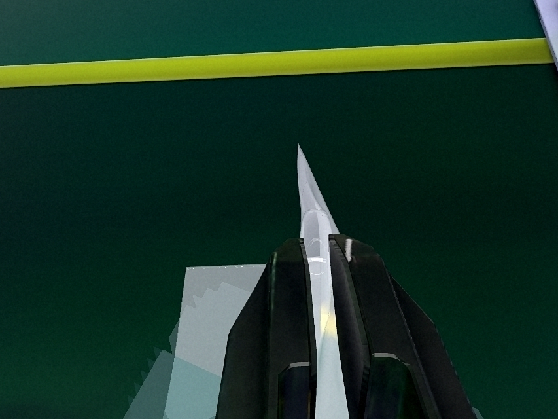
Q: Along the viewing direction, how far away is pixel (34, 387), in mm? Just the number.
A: 256
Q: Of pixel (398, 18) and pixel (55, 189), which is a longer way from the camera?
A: pixel (398, 18)
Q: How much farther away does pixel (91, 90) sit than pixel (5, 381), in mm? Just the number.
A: 137
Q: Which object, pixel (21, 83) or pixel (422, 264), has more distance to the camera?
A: pixel (21, 83)
